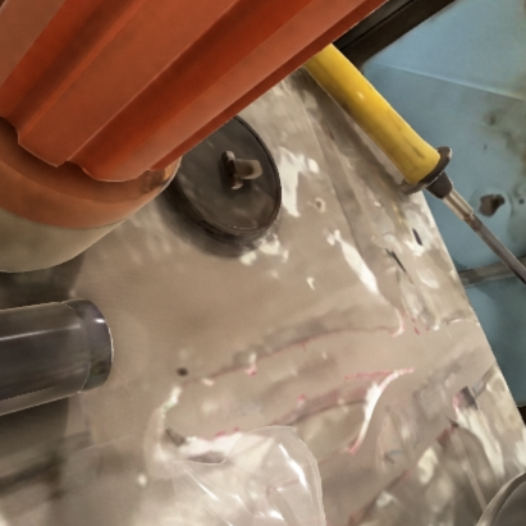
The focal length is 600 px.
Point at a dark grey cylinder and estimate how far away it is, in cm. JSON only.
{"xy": [0, 380], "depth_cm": 12.1}
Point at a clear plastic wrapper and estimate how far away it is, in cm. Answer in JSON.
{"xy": [264, 524], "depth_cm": 15.9}
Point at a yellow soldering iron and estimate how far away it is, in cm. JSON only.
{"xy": [424, 174], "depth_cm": 30.1}
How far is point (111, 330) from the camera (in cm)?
16.7
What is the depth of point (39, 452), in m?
0.142
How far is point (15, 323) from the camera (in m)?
0.127
